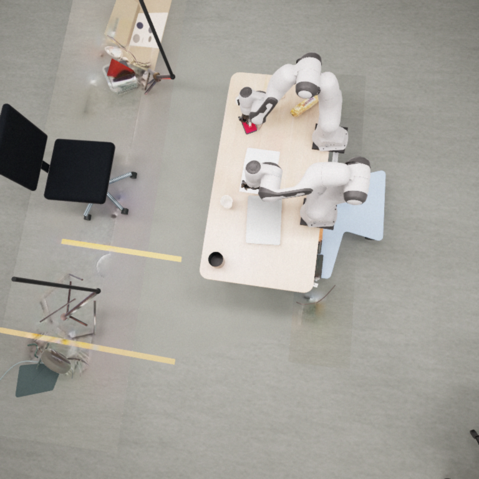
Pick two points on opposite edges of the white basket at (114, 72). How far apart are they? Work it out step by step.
Actual span ≈ 24.0 cm
Opposite edges: (107, 81), (132, 69)
Span in pixels = sqrt((132 - 107)^2 + (81 - 69)^2) = 28 px
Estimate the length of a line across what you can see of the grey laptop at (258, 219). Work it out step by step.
Actual span ≈ 21.0 cm
Opposite edges: (247, 219), (281, 221)
Span in pixels = sqrt((281 - 247)^2 + (221 - 219)^2) = 34 px
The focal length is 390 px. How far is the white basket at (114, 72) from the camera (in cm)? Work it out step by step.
Depth = focal length * actual span / span in pixels = 390 * 24.0 / 28 = 334.3 cm
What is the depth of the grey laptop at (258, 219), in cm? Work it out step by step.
Depth = focal length * actual span / span in pixels = 390 * 21.0 / 34 = 240.9 cm
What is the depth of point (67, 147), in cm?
284.7
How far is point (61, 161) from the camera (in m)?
2.828
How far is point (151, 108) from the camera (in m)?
3.401
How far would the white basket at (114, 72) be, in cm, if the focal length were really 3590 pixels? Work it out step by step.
Depth = focal length * actual span / span in pixels = 3590 * 24.0 / 28 = 3077.1 cm
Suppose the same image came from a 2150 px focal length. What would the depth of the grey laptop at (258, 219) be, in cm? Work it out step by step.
Depth = focal length * actual span / span in pixels = 2150 * 21.0 / 34 = 1327.9 cm
